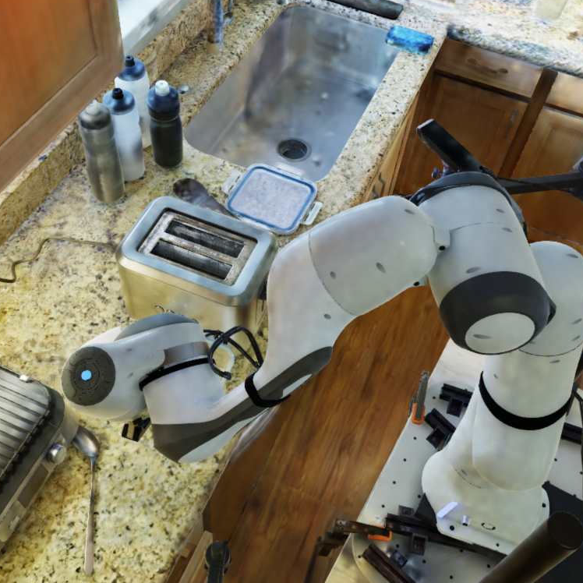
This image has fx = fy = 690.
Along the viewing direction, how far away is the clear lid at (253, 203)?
1.56 m
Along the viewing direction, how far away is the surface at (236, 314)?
1.20 m
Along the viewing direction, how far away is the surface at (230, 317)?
1.20 m
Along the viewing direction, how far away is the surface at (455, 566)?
1.22 m
